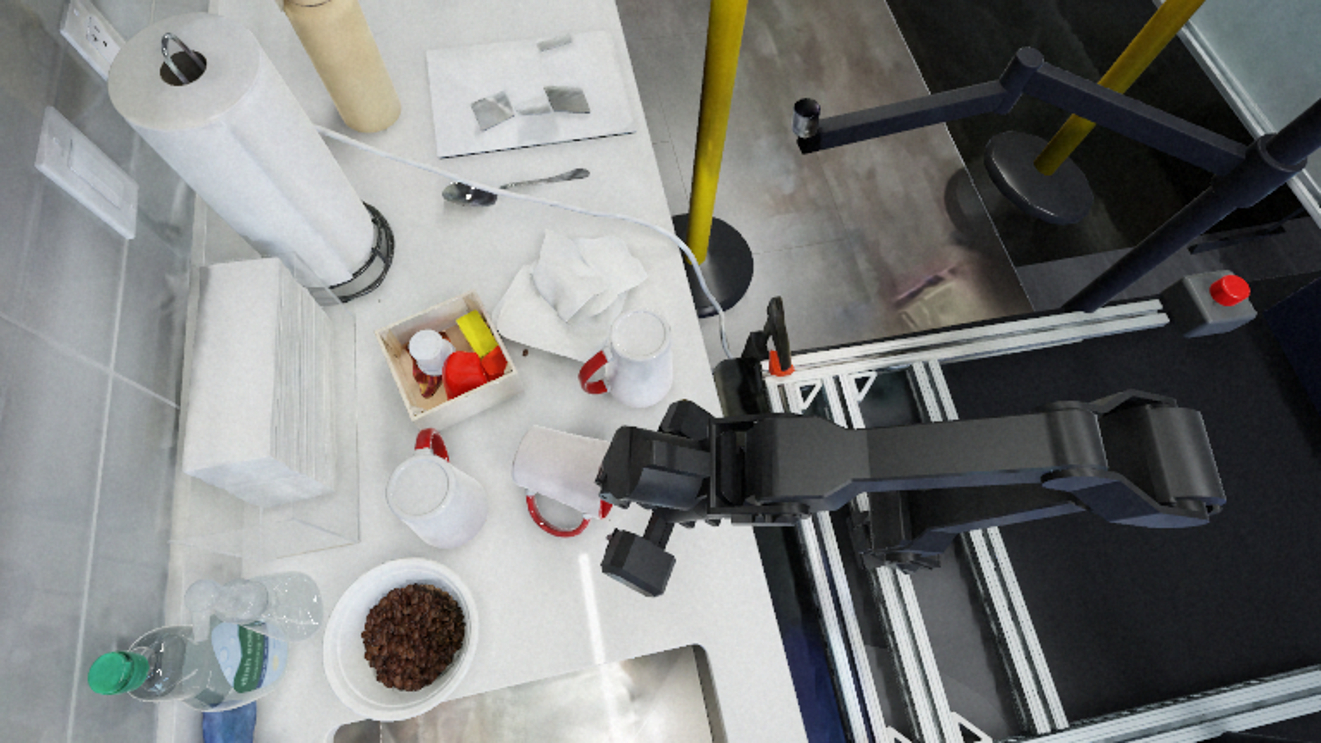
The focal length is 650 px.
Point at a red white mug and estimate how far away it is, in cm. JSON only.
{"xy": [565, 473], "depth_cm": 72.3}
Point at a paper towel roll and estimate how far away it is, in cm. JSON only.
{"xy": [279, 179], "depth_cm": 68.4}
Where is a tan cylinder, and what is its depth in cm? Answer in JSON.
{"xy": [368, 83], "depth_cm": 92.0}
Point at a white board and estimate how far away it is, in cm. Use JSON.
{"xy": [578, 95], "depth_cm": 102.7}
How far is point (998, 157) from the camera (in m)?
2.078
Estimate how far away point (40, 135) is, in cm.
58.4
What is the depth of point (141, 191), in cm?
71.3
